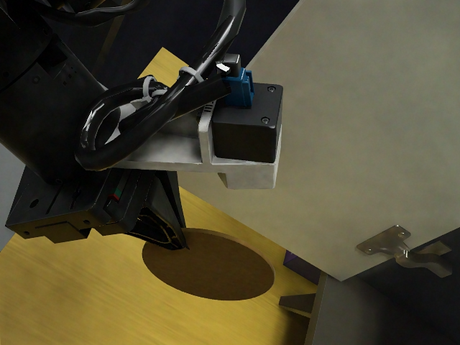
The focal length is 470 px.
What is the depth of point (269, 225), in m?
0.53
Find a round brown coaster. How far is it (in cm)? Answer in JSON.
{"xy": [226, 265], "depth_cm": 33.2}
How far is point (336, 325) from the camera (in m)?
0.54
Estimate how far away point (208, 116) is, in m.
0.21
